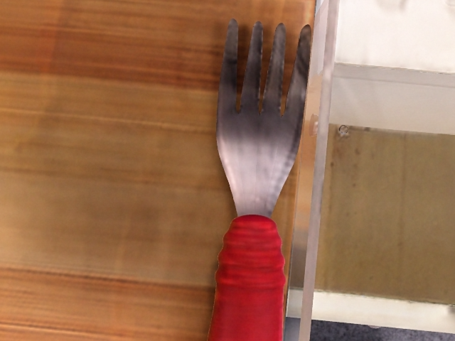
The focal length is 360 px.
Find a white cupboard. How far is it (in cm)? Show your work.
Location: (339, 309)
Opposite edges: (382, 326), (385, 297)
Apparent size = √((385 - 382)² + (326 - 297)²) = 29 px
Physical size ≈ 1.5 cm
Distance = focal length × physical size / apparent size = 360 × 1.5 / 29 = 18.6 cm
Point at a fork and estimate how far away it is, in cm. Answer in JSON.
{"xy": [247, 298], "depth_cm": 9.1}
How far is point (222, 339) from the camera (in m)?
0.092
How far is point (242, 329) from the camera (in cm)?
9.1
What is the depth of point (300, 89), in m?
0.103
